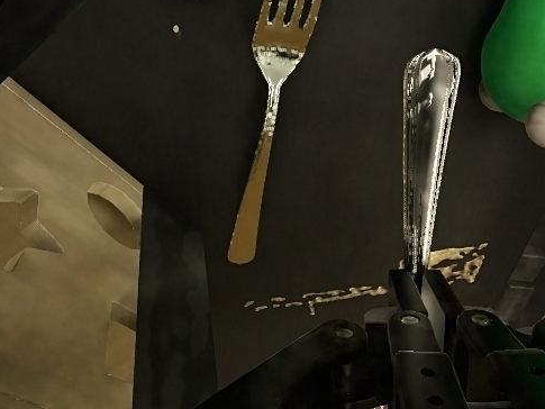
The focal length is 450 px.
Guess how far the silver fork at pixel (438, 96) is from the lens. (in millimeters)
~133 millimeters
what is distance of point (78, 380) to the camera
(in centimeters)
~13.6 centimeters
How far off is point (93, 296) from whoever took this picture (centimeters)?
~16.2 centimeters
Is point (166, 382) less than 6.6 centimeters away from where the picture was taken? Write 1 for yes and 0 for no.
0
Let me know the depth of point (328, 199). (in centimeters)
~27.2 centimeters
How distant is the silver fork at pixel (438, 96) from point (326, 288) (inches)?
~8.3 inches
